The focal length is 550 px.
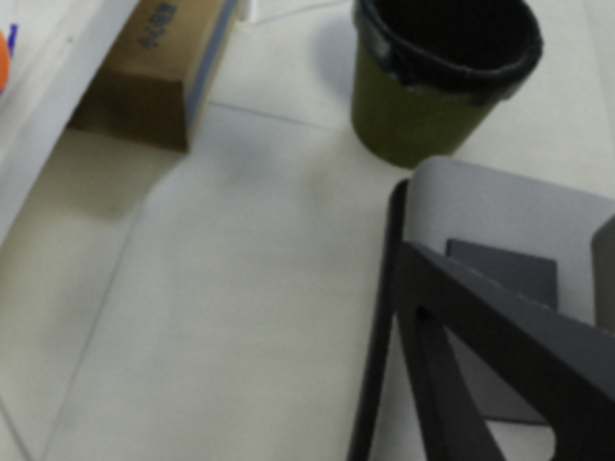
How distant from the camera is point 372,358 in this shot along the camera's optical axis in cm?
65.6

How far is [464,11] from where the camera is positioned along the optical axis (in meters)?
0.836

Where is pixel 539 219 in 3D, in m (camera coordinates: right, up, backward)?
(0.296, 0.006, -0.660)

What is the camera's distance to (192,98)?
780 mm

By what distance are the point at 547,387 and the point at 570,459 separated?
0.011 meters

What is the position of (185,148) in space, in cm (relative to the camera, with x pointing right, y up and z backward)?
(-19.1, 12.9, -83.9)

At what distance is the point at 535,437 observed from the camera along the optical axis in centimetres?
53.5

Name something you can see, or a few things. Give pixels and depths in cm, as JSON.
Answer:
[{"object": "bin", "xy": [458, 30], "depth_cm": 86.1}]

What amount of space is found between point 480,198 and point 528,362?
2.026 ft

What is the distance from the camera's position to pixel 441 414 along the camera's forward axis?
0.334 ft

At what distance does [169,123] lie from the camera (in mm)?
787

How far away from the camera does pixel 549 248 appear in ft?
2.109

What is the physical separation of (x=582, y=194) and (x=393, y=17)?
0.411 meters

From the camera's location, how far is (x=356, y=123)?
2.977ft
